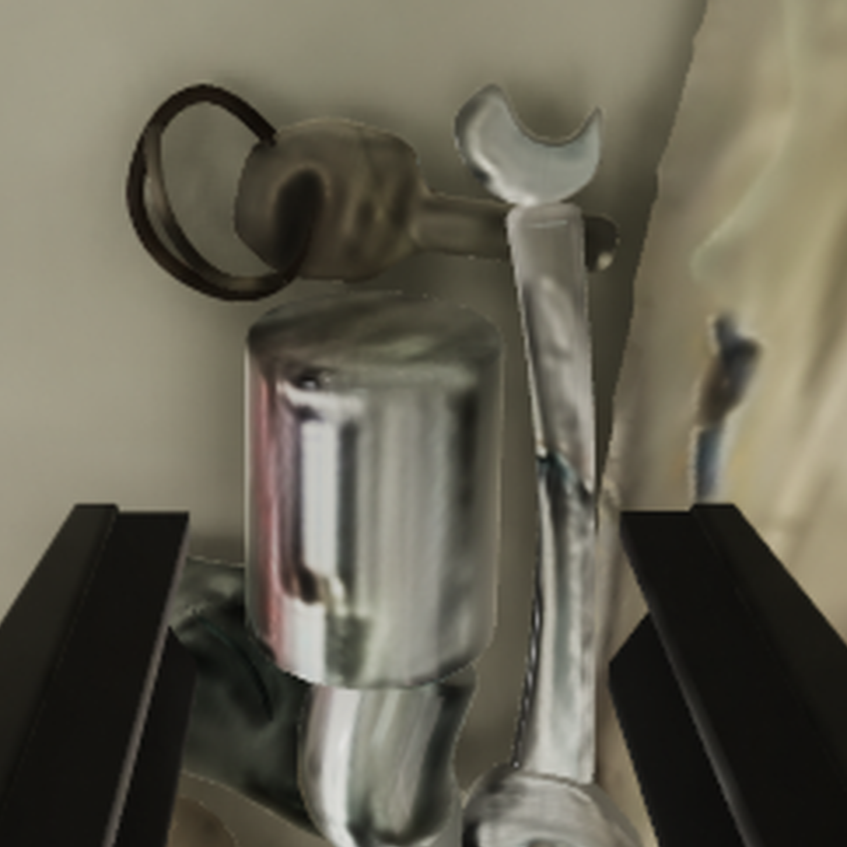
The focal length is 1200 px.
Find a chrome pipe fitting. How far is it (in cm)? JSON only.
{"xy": [404, 372], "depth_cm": 13.1}
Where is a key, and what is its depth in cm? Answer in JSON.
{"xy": [306, 190], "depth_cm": 15.1}
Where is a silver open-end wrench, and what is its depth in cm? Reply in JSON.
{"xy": [561, 635], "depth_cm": 16.6}
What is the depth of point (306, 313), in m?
0.149
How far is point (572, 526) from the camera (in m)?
0.162
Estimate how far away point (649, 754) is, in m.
0.115
